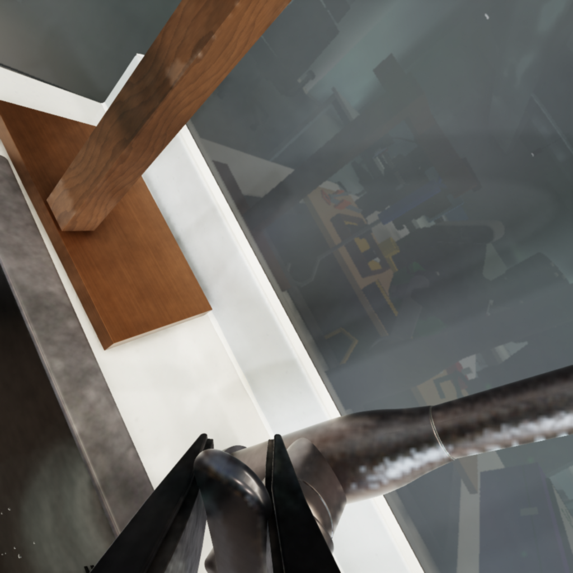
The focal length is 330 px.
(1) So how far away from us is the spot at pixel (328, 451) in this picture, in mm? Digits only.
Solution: 160
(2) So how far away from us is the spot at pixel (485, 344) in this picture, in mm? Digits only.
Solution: 193
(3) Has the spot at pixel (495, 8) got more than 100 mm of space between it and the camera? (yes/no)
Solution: yes
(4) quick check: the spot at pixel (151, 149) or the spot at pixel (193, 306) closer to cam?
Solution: spot at pixel (151, 149)
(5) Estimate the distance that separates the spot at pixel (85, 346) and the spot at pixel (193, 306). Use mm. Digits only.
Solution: 78
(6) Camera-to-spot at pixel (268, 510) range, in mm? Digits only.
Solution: 69
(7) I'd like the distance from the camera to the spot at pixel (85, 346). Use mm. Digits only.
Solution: 183
